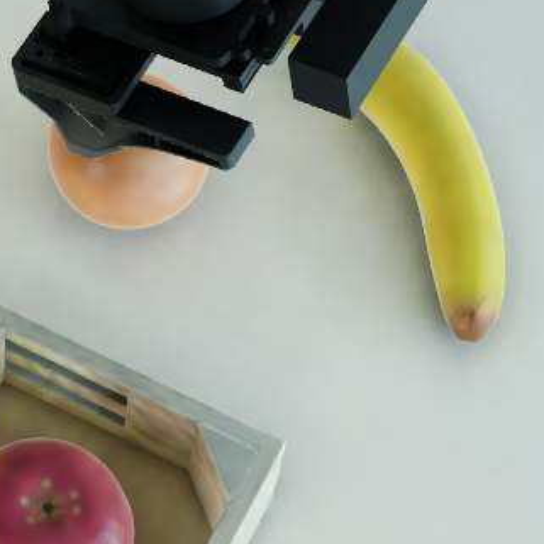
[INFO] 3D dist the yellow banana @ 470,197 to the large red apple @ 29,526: 0.26 metres
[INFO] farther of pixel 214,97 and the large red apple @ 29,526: Pixel 214,97
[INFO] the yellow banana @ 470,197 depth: 1.32 metres
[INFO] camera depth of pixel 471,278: 1.31 metres
